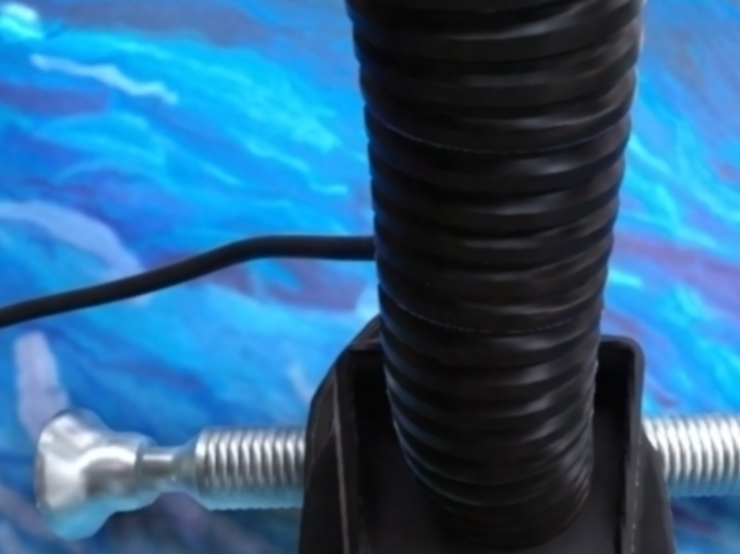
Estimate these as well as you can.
How far back from the lens is the black lamp power cord seen at [336, 249]? In centimeters, please. Answer: 11.4 cm.
what is distance of the spot at pixel [497, 446] to the camera
In centimeters, please. Answer: 6.9 cm.
Is the spot at pixel [92, 321] at a shallower depth than the spot at pixel [608, 89]? Answer: No.
How far does the camera sit from the spot at pixel [287, 428]? In centimeters, please. Answer: 14.8 cm.
Need depth of the spot at pixel [415, 331] from the camera. In centimeters, please. Answer: 6.6 cm.
how far the spot at pixel [147, 517] from the black lamp power cord seen at [336, 249]
In centimeters, please. Answer: 8.4 cm.
depth from camera for the spot at pixel [459, 366]
In centimeters, please. Answer: 6.6 cm.
How much distance separates the camera from the spot at pixel [147, 517]? In centimeters, please. Answer: 16.5 cm.
